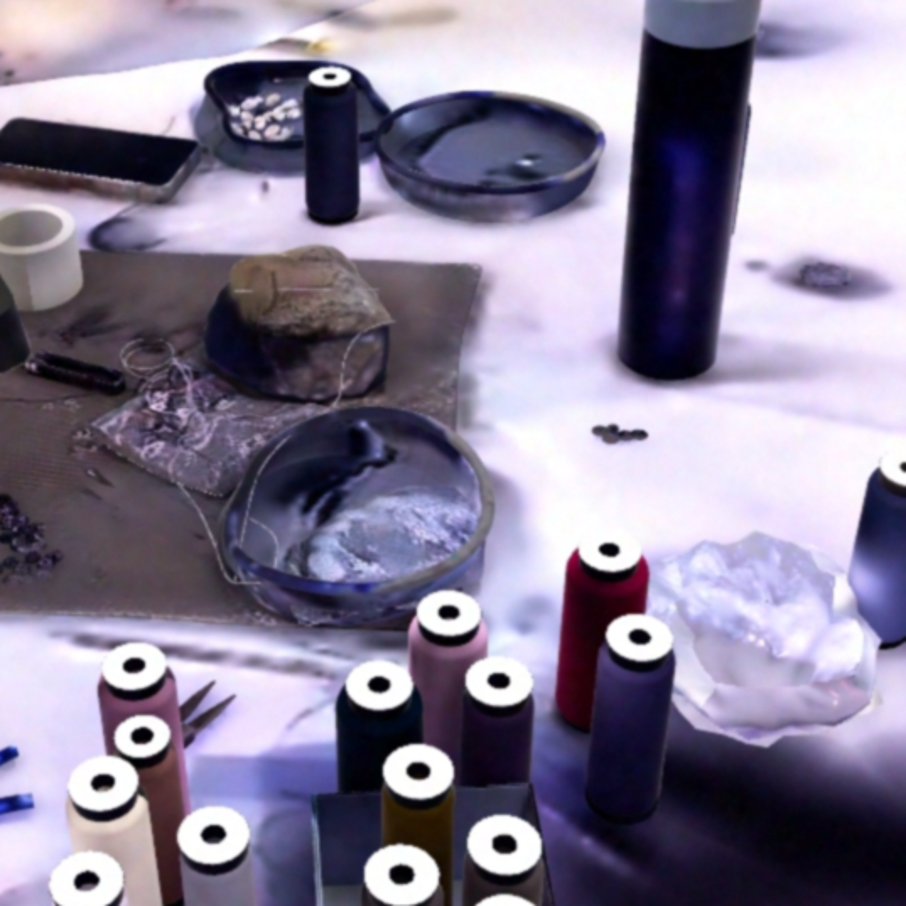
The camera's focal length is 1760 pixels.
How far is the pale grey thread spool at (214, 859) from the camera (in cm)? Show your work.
Physical size ≈ 2.8 cm
Endpoints: (180, 863), (251, 856)
Size in the image = √((251 - 180)² + (863 - 856)²) = 71 px
Depth = focal length × physical size / size in the image = 1760 × 2.8 / 71 = 69.4 cm
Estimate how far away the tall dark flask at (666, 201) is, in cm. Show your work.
Physical size ≈ 6.1 cm
Endpoints: (627, 199), (735, 207)
Size in the image = √((735 - 627)² + (207 - 199)²) = 108 px
Depth = focal length × physical size / size in the image = 1760 × 6.1 / 108 = 99.4 cm
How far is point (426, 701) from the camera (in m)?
0.79
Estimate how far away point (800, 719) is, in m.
0.83
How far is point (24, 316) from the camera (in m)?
1.17
